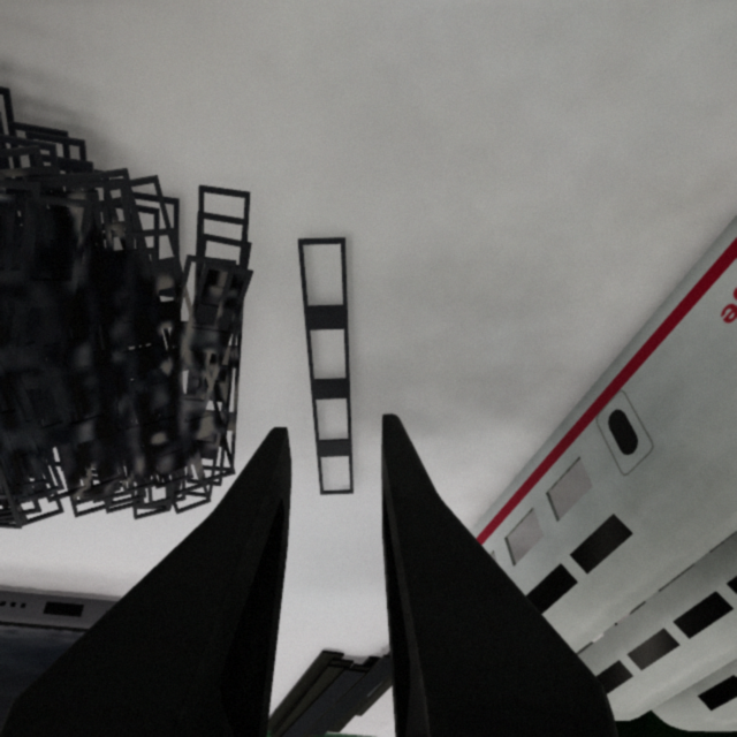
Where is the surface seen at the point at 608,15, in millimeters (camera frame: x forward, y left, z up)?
(106, -39, 57)

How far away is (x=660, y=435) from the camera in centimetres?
13.8

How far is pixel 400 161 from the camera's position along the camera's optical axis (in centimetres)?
12.2

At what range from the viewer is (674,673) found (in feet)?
0.63

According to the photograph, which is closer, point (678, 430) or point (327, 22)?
point (327, 22)

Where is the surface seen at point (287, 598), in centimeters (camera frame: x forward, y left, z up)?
(22.9, 2.8, -8.0)

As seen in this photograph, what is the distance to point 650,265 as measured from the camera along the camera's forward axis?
0.14 m

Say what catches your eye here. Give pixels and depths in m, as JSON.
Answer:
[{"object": "dark flat strip", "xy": [349, 697], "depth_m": 0.278}, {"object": "black window strip", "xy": [340, 314], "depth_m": 0.143}]

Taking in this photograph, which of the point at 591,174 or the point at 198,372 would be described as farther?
the point at 198,372

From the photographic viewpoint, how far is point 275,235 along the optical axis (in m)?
0.13

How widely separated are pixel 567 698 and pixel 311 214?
0.09 m

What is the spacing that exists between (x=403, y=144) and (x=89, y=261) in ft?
0.20

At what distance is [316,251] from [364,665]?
191mm

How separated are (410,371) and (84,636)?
95mm

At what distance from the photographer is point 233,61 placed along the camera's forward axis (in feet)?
0.35

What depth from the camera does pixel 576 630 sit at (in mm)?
170

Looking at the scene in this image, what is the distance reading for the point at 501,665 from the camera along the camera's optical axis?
7.3 centimetres

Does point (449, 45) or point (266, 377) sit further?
point (266, 377)
